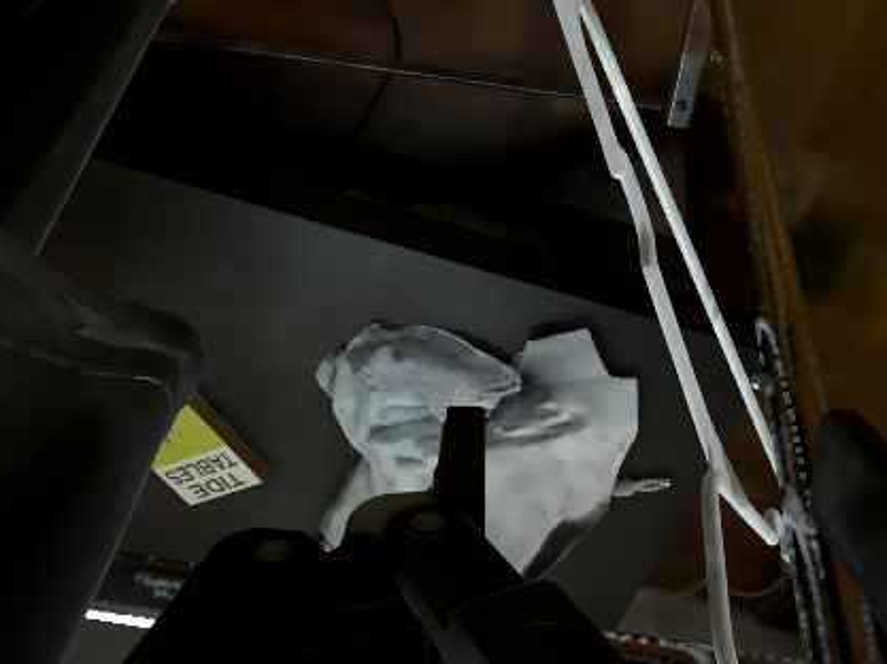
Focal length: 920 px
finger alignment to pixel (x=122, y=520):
98mm to the left, 16mm down
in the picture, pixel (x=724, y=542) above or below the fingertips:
below
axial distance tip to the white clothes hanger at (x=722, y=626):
91mm
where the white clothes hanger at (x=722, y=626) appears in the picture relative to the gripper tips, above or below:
below
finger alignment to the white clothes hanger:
44mm to the right, 108mm down
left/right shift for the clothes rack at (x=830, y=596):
89mm to the right
